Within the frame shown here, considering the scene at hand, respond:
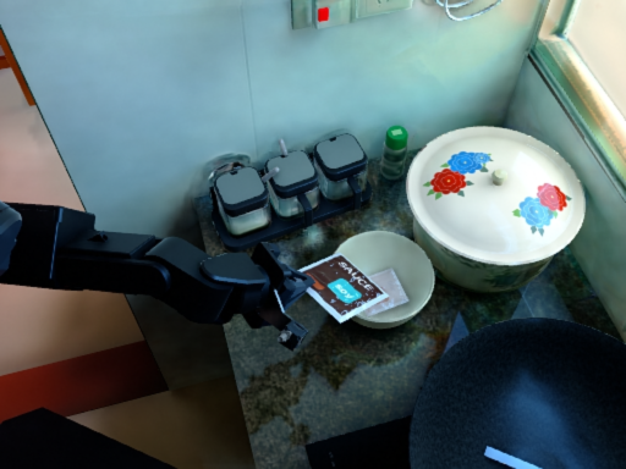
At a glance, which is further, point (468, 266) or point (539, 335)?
point (468, 266)

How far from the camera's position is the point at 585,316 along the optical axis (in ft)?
3.583

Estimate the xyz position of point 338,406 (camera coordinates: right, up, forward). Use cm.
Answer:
(3.6, -25.0, 101.3)

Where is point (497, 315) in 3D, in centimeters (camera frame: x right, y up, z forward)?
(28.9, -12.8, 109.4)

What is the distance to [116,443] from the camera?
1508mm

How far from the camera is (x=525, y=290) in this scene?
112.0cm

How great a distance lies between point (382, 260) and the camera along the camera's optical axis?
1.123 metres

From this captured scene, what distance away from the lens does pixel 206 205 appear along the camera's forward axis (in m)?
1.221

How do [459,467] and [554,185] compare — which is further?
[554,185]

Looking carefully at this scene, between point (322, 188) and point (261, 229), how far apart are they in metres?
0.129

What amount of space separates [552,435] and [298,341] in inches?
14.12

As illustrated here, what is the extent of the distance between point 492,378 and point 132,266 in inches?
18.95

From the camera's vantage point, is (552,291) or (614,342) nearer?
(614,342)

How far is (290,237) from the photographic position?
118.1 centimetres

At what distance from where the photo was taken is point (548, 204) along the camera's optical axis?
1027 millimetres

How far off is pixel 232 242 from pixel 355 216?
21.6 centimetres

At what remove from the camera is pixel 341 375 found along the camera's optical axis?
1039 millimetres
